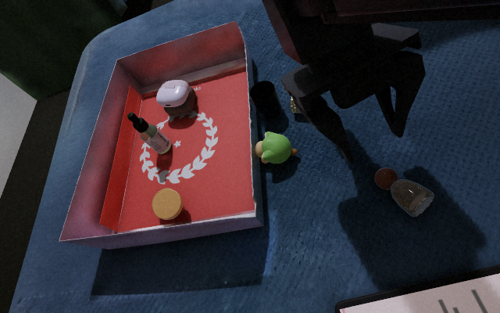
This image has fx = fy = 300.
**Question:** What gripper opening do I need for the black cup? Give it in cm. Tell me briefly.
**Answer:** The black cup has a width of 3.3 centimetres.

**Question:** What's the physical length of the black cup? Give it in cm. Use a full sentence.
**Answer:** The longest visible dimension of the black cup is 5.5 centimetres.

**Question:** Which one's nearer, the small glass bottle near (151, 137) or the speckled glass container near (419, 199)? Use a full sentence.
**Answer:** Of the small glass bottle near (151, 137) and the speckled glass container near (419, 199), nearest the camera position is the speckled glass container.

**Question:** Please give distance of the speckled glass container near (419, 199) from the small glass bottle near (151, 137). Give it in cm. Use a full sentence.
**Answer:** A straight line from the speckled glass container near (419, 199) to the small glass bottle near (151, 137) would be 34.2 centimetres long.

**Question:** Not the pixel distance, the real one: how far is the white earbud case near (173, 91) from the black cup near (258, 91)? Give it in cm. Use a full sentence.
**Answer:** The white earbud case near (173, 91) and the black cup near (258, 91) are 13.7 centimetres apart.

